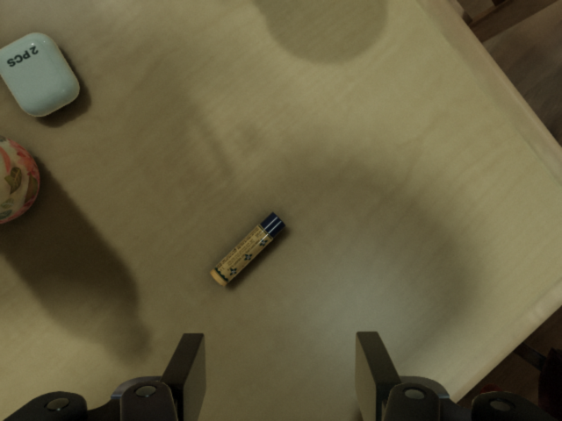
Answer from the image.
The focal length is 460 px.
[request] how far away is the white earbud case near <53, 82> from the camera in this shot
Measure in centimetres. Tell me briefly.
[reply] Depth: 32.5 cm.
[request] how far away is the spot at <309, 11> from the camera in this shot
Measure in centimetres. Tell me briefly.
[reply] Depth: 36.0 cm.
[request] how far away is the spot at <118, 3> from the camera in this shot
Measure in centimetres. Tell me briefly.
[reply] Depth: 34.6 cm.
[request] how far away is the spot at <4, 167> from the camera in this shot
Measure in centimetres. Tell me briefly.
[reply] Depth: 29.3 cm.
